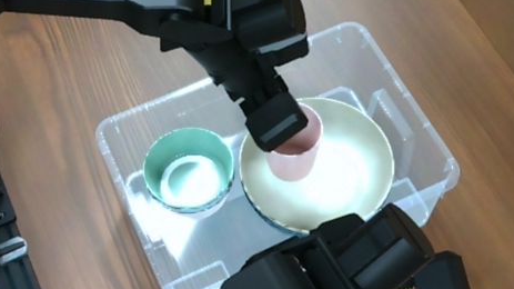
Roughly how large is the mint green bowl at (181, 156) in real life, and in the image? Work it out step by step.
Physical size: about 11.9 cm
Edge pixels: (143, 168), (234, 168)
Apparent size = 234 - 143 = 91 px
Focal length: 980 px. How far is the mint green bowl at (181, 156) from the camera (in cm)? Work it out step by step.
Depth = focal length * physical size / apparent size = 980 * 11.9 / 91 = 128.2 cm
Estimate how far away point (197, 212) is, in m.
1.26
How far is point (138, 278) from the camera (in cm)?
127.6
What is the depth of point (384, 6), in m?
1.50
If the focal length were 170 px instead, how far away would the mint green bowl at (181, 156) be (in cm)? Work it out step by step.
Depth = focal length * physical size / apparent size = 170 * 11.9 / 91 = 22.2 cm
